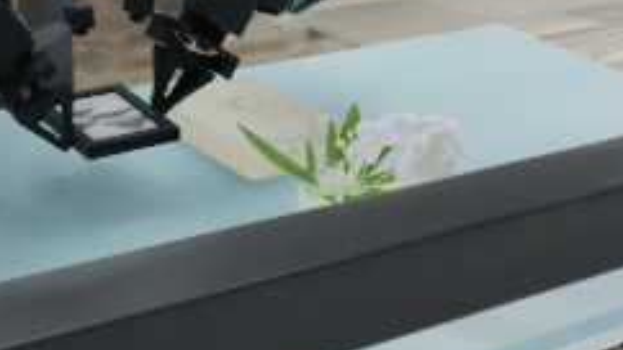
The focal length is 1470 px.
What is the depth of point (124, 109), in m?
1.664
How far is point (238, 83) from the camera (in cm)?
190.7
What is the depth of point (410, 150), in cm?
145.8
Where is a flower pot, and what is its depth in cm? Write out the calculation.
Position in the image: (338, 184)
Opposite edges: (275, 165), (455, 123)
Apparent size = sqrt((455 - 275)**2 + (165 - 123)**2) = 185 px
Actual size ~ 19.0 cm
Depth = focal length * actual size / apparent size = 1470 * 19.0 / 185 = 151.0 cm
